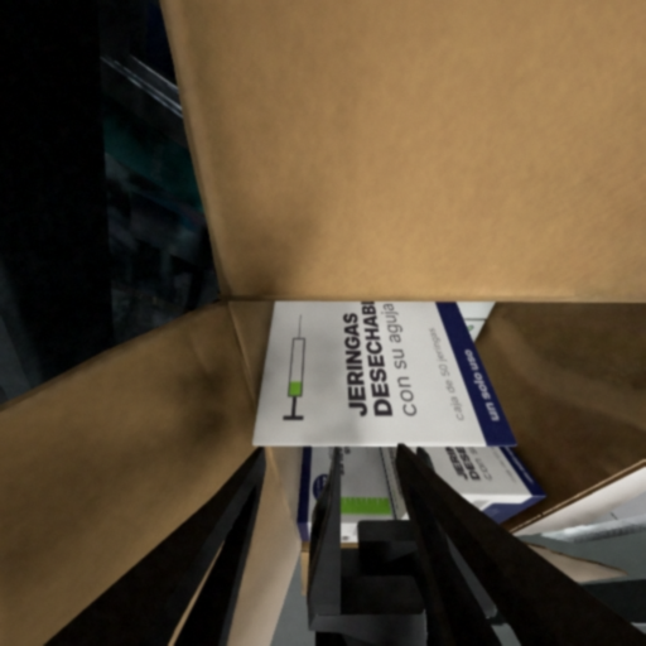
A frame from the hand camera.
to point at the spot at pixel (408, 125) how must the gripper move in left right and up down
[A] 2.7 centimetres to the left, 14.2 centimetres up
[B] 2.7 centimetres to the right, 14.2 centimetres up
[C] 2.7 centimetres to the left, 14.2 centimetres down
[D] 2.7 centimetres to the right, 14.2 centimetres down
[B]
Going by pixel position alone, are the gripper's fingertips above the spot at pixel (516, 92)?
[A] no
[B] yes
[A]
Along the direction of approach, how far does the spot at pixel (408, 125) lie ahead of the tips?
1.2 centimetres
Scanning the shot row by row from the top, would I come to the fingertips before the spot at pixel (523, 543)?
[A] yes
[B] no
[A]
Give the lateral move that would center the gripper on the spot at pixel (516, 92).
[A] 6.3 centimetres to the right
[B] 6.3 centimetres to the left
[A]
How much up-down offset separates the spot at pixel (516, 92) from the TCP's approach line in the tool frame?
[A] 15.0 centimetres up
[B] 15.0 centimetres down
[A]
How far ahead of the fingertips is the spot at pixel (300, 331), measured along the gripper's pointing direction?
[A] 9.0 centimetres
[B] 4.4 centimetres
[A]
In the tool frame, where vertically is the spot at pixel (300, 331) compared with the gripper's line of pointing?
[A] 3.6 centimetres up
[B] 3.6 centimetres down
[A]
